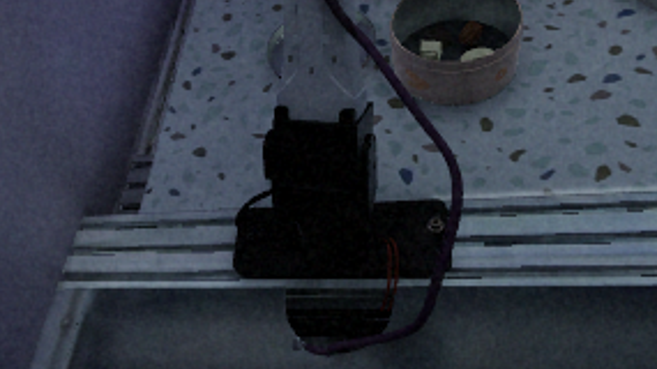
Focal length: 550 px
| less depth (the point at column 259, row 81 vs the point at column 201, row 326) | the point at column 201, row 326 |
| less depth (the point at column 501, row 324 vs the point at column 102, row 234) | the point at column 501, row 324 |
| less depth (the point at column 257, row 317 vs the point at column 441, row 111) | the point at column 257, row 317 |
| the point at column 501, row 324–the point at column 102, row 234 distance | 40.7 cm |
